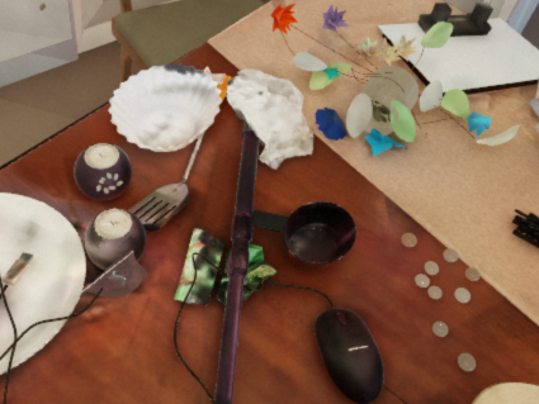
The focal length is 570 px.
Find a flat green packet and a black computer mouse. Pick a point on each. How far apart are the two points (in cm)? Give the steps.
Flat green packet: at (201, 239), depth ≈ 69.1 cm
Black computer mouse: at (357, 359), depth ≈ 60.9 cm
Gap in the image plane ≈ 21.4 cm
Depth gap = 69.1 - 60.9 = 8.2 cm
Total distance = sqrt(gap in the image plane^2 + depth gap^2) = sqrt(21.4^2 + 8.2^2) = 22.9 cm
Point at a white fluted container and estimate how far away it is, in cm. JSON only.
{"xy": [152, 117], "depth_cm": 82.1}
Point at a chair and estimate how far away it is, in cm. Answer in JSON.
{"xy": [165, 44], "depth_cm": 145.0}
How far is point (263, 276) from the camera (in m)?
0.661
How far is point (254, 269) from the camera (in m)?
0.669
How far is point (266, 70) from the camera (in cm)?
94.5
